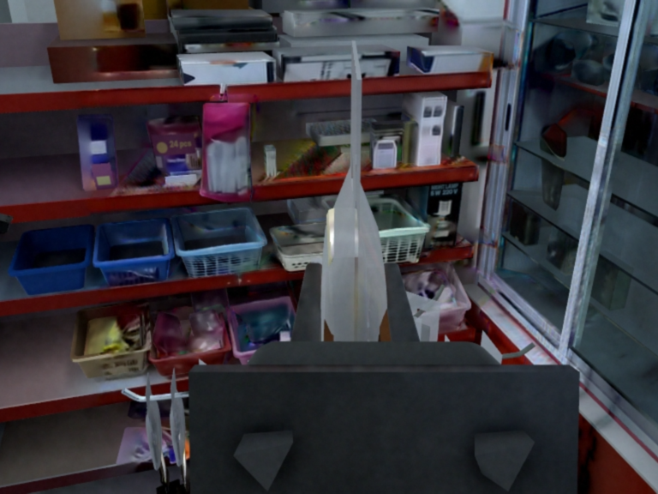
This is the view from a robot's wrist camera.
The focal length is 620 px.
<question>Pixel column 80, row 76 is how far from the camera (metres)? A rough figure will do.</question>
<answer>Somewhere near 1.87 m.</answer>
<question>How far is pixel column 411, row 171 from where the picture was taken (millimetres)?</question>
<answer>Looks like 2105 mm.</answer>
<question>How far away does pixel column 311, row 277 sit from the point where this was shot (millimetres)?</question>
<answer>142 mm, roughly.</answer>
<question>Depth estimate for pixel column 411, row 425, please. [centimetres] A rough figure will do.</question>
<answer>It's 4 cm away.</answer>
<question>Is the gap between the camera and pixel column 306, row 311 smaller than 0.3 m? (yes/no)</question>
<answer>Yes</answer>
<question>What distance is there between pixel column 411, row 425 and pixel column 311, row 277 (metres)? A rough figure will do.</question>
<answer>Best guess: 0.10 m.</answer>
